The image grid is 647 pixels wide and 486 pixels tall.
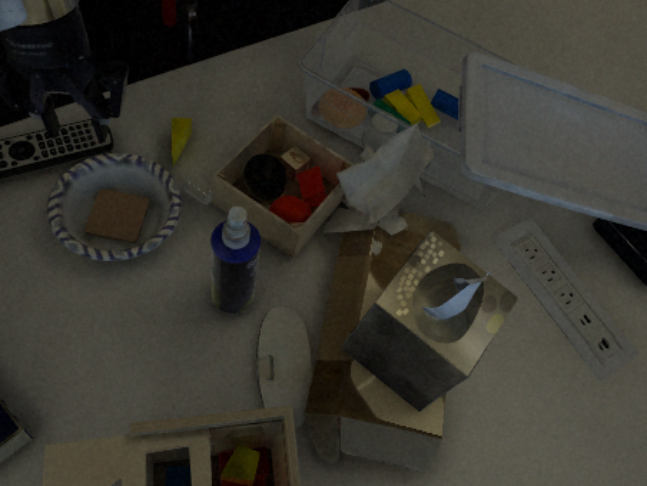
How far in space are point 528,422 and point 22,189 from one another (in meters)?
0.680

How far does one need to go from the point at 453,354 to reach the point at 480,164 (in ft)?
0.899

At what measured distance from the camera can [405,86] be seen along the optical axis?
0.967m

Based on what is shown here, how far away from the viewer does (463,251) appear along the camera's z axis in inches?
33.91

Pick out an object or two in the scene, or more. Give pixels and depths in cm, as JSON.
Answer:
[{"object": "white bin lid", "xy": [497, 124], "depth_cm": 80.8}, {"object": "patterned paper bowl", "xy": [66, 201], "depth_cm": 78.4}, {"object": "small yellow block", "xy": [182, 132], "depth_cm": 85.0}, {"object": "white crumpled paper", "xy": [365, 204], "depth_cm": 79.0}, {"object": "tissue box", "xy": [450, 346], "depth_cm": 59.6}]

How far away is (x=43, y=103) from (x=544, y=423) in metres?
0.673

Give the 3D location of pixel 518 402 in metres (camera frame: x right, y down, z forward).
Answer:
(0.239, 0.194, 0.768)

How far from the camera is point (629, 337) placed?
2.739 ft

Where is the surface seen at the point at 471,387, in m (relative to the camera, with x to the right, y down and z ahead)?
(0.181, 0.176, 0.769)

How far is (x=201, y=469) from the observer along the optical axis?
1.834 ft

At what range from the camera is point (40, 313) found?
73.8cm

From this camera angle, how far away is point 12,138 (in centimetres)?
81.7

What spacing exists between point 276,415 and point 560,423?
38.3 cm

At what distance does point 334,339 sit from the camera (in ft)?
2.385

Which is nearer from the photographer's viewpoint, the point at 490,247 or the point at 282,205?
the point at 282,205

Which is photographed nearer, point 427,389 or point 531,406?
point 427,389

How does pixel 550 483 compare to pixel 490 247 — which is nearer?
pixel 550 483

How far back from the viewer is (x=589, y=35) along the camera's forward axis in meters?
1.130
